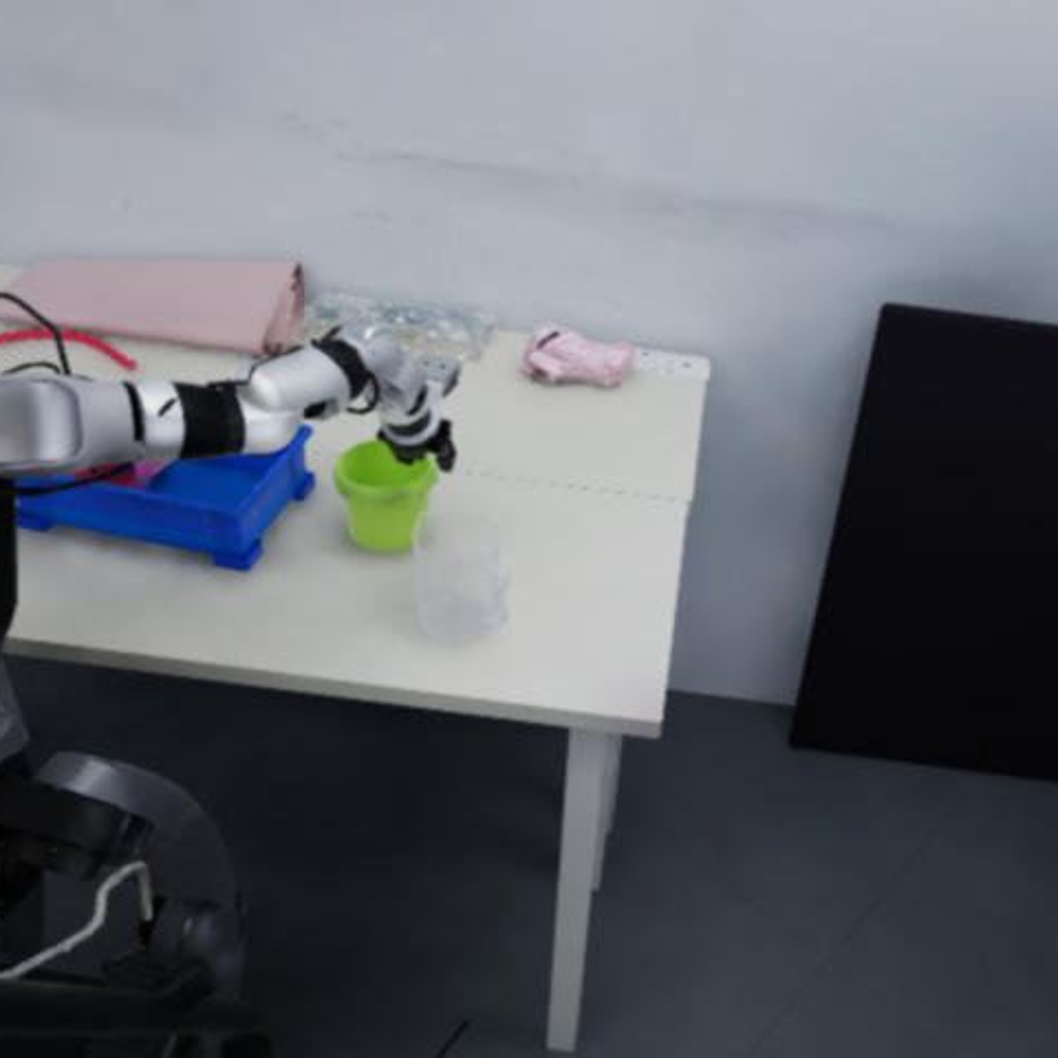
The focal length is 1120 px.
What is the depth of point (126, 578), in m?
1.246
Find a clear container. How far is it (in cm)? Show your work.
Position in the image: (452, 602)
Endpoints: (457, 509), (468, 641)
Size in pixels = √((468 − 457)² + (641 − 509)²) = 132 px
Real size ≈ 14.4 cm
Depth = focal length × real size / size in pixels = 1120 × 14.4 / 132 = 122.2 cm
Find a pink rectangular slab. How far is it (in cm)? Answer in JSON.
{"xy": [272, 298], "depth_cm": 168.8}
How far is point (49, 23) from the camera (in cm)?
159.4
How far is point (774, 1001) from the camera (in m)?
1.746
